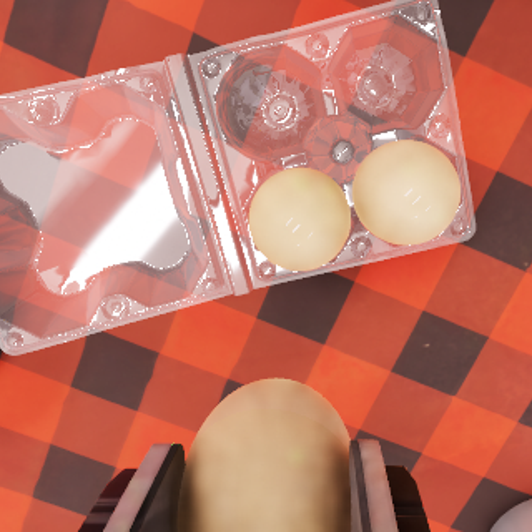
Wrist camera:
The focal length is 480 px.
end effector lateral offset to the egg at 300,226: right: 0.6 cm
tool-frame up/down offset to the egg at 300,226: up: 4.6 cm
forward distance from the jaw tips along the gripper's pointing direction to the egg at 300,226: 7.7 cm
